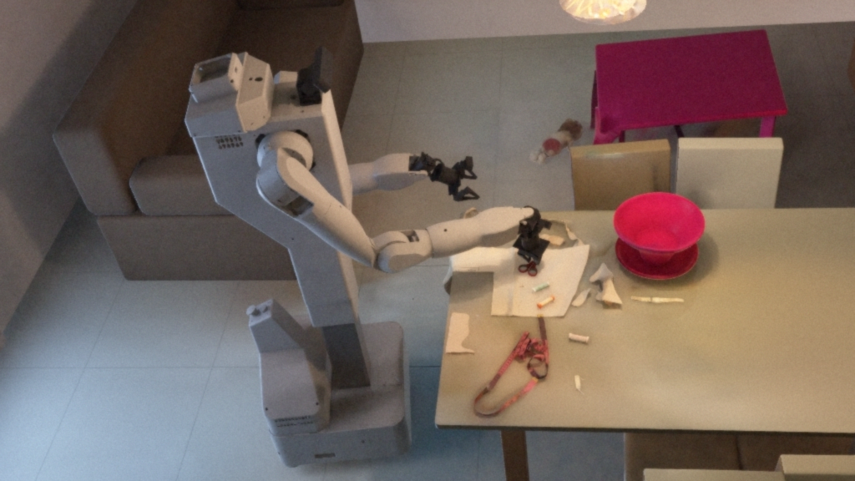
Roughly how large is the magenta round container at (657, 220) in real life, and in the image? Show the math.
True size ~ 24.7 cm
Edges: (618, 235), (701, 235)
Size in the image = 701 - 618 = 83 px
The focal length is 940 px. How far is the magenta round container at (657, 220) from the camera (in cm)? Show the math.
Depth = focal length * true size / size in the image = 940 * 24.7 / 83 = 279.7 cm
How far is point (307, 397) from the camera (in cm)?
332.2
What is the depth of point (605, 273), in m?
2.97
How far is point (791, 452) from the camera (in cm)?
284.9
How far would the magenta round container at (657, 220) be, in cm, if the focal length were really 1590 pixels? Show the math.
Depth = focal length * true size / size in the image = 1590 * 24.7 / 83 = 473.2 cm
